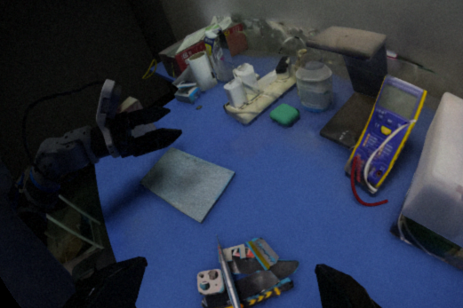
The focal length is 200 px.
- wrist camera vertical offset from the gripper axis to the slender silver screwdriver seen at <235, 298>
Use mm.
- 121 mm down in the wrist view.
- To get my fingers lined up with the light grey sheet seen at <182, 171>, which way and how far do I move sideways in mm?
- Best guess: 112 mm to the left.
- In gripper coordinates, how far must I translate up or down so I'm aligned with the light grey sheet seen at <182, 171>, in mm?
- It's 47 mm down.
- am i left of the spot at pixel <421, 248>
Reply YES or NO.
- YES.
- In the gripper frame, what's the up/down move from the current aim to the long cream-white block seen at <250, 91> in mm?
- 96 mm up relative to the gripper axis.
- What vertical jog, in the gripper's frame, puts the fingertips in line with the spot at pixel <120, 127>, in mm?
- Go 45 mm up.
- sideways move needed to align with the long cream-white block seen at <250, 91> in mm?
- 11 mm to the right, approximately.
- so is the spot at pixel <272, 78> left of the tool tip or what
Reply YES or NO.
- NO.
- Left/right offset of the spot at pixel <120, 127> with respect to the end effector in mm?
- Something like 174 mm to the left.
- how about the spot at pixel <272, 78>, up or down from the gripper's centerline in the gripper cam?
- The gripper should go up.
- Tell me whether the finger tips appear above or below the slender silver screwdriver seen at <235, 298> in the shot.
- The finger tips appear above the slender silver screwdriver seen at <235, 298> in the shot.
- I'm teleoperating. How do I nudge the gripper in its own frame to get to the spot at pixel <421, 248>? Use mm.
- Shift 216 mm to the right, 85 mm down and 57 mm forward.
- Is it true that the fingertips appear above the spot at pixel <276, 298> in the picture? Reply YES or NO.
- YES.
